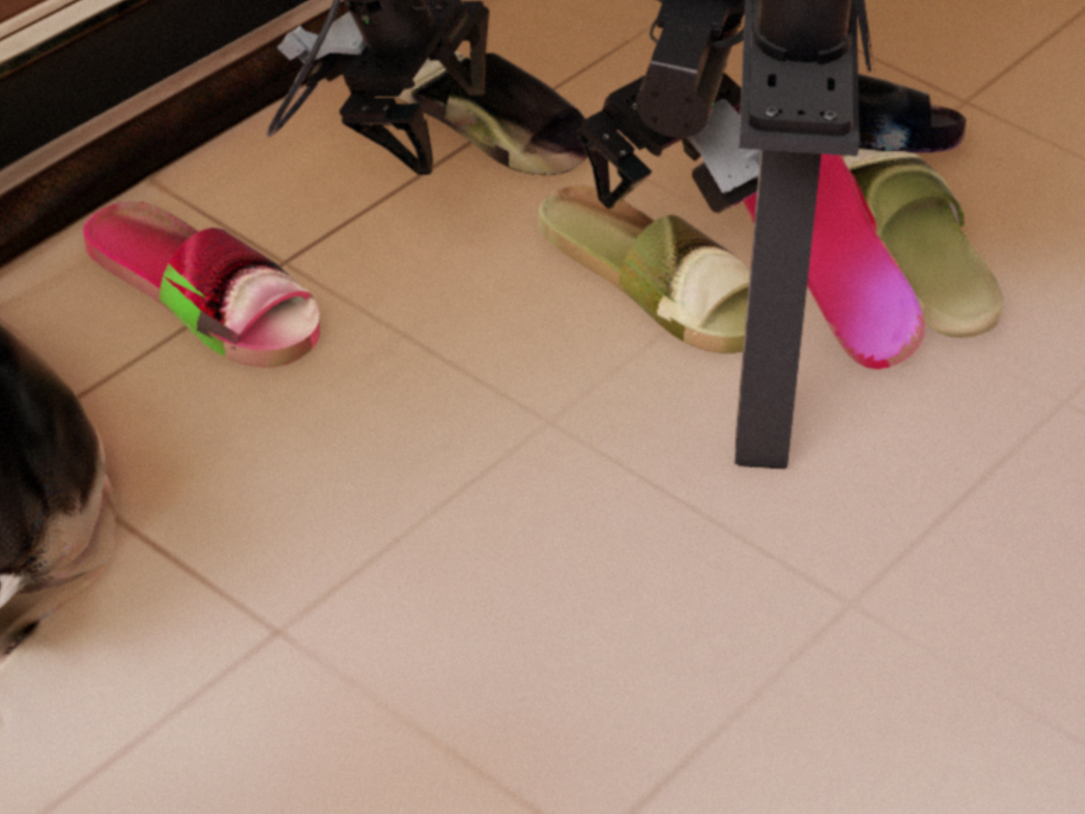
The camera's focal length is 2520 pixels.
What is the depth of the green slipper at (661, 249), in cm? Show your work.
Physical size ≈ 8.0 cm
Edges: (627, 295), (684, 219)
Size in the image = √((684 - 627)² + (295 - 219)²) = 95 px
Depth = focal length · physical size / size in the image = 2520 · 8.0 / 95 = 212.2 cm
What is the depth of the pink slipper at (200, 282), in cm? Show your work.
Physical size ≈ 8.4 cm
Edges: (176, 316), (235, 236)
Size in the image = √((235 - 176)² + (316 - 236)²) = 99 px
Depth = focal length · physical size / size in the image = 2520 · 8.4 / 99 = 213.8 cm
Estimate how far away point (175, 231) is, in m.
2.15
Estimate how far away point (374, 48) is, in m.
2.00
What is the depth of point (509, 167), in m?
2.27
